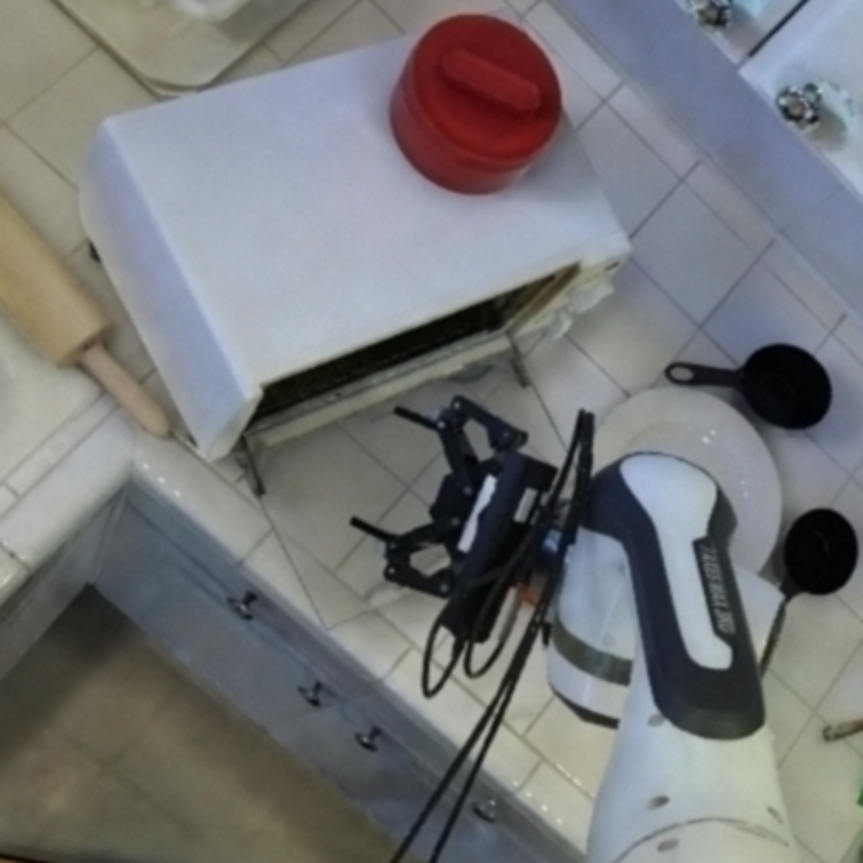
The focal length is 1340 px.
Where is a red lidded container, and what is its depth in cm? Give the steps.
Position in the image: (476, 86)
Edges: (436, 184), (515, 27)
Span in pixels = √((515 − 436)² + (184 − 27)²) = 176 px
Real span ≈ 13.2 cm
Distance from the camera = focal length × real span ÷ span in pixels = 1340 × 13.2 ÷ 176 = 100.5 cm
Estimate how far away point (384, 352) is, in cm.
117.9
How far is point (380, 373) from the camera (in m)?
1.16
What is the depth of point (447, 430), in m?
1.01
